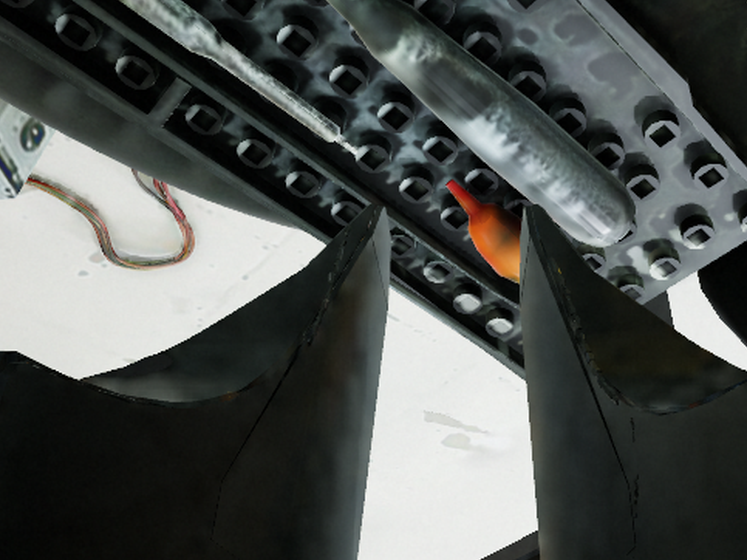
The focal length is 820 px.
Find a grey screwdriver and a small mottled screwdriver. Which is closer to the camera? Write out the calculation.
Grey screwdriver: pixel (590, 198), depth ≈ 26.2 cm
Small mottled screwdriver: pixel (175, 19), depth ≈ 23.4 cm
Compare the depths: 23.4 < 26.2
Closer to the camera: small mottled screwdriver
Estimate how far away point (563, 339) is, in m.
0.093
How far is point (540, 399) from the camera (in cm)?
11.9
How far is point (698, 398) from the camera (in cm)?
6.4
